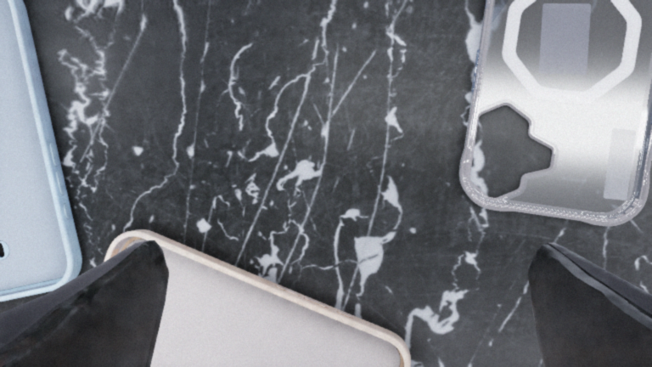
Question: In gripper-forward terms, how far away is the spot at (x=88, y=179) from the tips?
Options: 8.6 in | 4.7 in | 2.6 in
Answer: 4.7 in

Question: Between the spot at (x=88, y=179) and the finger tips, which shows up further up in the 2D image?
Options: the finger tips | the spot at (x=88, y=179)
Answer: the spot at (x=88, y=179)

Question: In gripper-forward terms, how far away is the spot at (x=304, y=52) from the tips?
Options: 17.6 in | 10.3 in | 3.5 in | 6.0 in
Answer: 6.0 in

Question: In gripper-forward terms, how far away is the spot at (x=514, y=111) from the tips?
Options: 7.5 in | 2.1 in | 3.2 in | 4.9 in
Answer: 4.9 in

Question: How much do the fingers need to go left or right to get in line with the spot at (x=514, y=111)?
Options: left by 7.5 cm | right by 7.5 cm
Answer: right by 7.5 cm

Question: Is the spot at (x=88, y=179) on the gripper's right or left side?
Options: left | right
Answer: left

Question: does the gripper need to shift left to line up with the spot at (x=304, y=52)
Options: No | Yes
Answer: Yes

